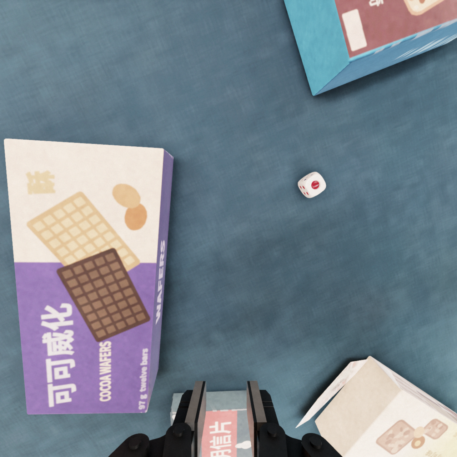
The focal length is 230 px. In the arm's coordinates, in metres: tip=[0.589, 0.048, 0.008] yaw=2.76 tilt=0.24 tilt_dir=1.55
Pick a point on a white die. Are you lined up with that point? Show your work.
White die: at (315, 180)
Going straight down, the gripper lands at: (219, 319)
Gap right in the picture ≈ 0.085 m
Gap up in the picture ≈ 0.140 m
Picture right, in the arm's axes = (cos(yaw), sin(yaw)) = (cos(2.76), sin(2.76)) = (-0.928, 0.372)
Picture up, in the arm's axes = (-sin(yaw), cos(yaw)) = (-0.372, -0.928)
Move = gap right × picture right + gap up × picture up = 0.085 × (-0.928, 0.372) + 0.140 × (-0.372, -0.928) = (-0.131, -0.098) m
Goal = tip + move = (0.589, 0.048) + (-0.131, -0.098) = (0.458, -0.050) m
Distance to move = √((-0.131)² + (-0.098)²) = 0.164 m
Lined up (within 0.02 m)? 0.164 ≥ 0.02, so no
